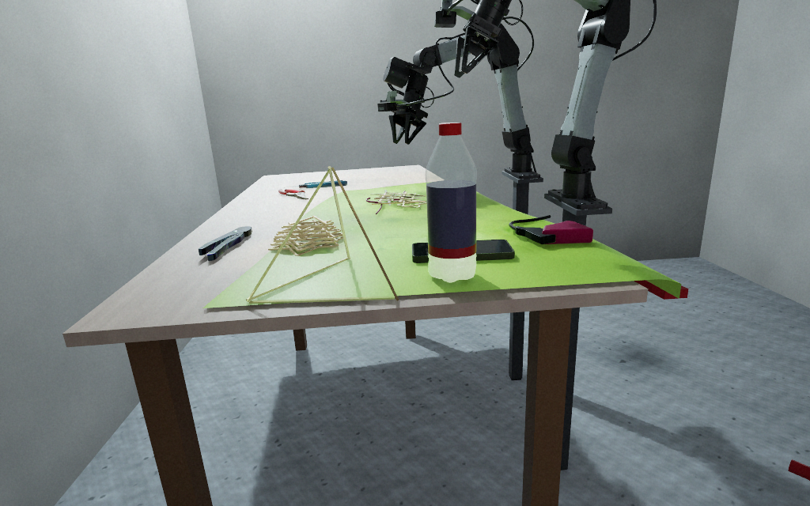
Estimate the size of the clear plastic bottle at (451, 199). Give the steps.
Physical span ≈ 19.6 cm
Edge pixels: (451, 135), (451, 282)
Apparent span = 282 - 135 = 147 px
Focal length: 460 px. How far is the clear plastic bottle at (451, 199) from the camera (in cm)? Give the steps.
Distance = focal length * physical span / apparent span = 460 * 19.6 / 147 = 61.3 cm
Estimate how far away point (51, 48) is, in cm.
138.1
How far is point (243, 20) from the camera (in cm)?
244.0
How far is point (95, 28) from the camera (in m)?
1.605
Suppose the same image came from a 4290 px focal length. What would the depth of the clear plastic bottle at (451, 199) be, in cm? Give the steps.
Distance = focal length * physical span / apparent span = 4290 * 19.6 / 147 = 572.0 cm
